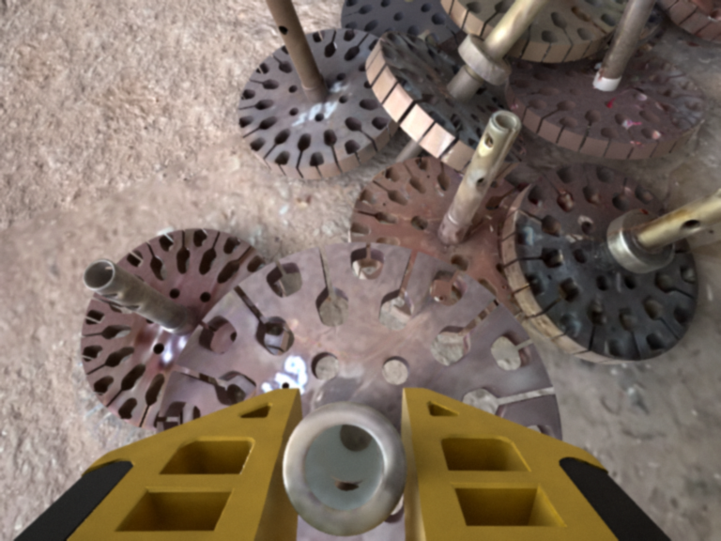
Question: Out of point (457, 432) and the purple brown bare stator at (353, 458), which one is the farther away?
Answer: the purple brown bare stator at (353, 458)

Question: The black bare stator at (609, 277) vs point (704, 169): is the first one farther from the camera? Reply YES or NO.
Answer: NO

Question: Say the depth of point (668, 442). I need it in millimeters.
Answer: 299 mm

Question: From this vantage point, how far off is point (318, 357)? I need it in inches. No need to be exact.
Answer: 7 in

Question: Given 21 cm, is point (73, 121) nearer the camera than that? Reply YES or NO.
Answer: NO

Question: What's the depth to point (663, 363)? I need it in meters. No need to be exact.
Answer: 0.32 m

